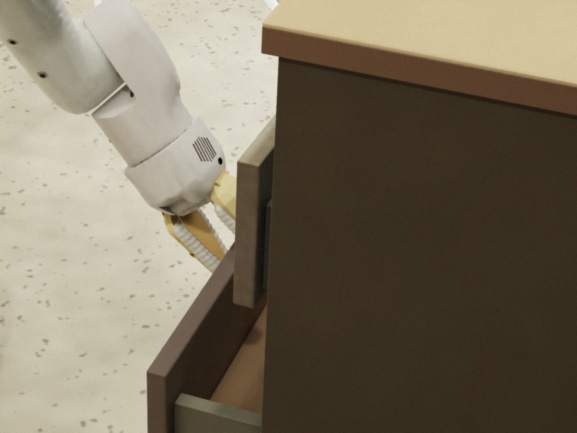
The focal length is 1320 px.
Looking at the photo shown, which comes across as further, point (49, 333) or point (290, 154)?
point (49, 333)

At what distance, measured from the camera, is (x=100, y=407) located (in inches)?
74.19

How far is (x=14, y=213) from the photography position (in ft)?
7.501

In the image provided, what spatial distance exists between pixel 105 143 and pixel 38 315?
0.534m

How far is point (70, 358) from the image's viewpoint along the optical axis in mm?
1971

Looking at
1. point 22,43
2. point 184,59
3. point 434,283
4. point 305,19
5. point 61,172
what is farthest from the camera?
point 184,59

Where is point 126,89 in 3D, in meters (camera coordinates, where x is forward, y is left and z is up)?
(1.284, 0.158, 0.124)

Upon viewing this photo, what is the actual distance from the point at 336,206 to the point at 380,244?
45mm

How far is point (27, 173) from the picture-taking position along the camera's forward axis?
2396 mm

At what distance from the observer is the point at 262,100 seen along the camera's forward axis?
2.668m

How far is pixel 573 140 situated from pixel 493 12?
0.124m

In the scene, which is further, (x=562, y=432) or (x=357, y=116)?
(x=562, y=432)

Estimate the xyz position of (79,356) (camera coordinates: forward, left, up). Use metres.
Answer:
(1.975, 0.313, -0.210)

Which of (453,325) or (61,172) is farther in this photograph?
(61,172)

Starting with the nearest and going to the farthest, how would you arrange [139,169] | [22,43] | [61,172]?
[22,43]
[139,169]
[61,172]

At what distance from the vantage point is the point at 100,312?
2065 millimetres

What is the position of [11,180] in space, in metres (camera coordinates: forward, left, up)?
(2.374, 0.499, 0.065)

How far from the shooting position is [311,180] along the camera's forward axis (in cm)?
99.5

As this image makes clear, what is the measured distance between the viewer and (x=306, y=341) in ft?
3.539

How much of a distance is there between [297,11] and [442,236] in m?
0.198

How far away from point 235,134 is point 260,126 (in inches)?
2.39

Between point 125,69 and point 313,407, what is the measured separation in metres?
0.375

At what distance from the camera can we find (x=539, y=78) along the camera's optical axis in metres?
0.887
